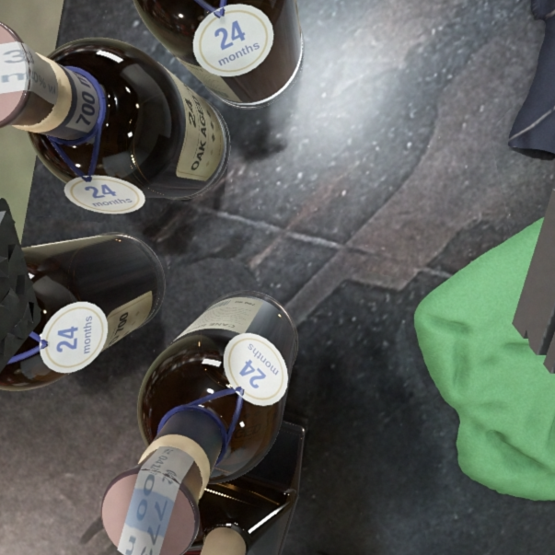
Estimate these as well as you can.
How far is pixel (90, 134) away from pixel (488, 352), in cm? 34.8
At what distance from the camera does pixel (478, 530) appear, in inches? 17.1
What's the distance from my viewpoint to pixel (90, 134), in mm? 225
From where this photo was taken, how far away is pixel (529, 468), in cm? 40.5
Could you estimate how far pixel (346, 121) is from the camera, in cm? 38.1
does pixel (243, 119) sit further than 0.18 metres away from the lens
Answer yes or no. Yes
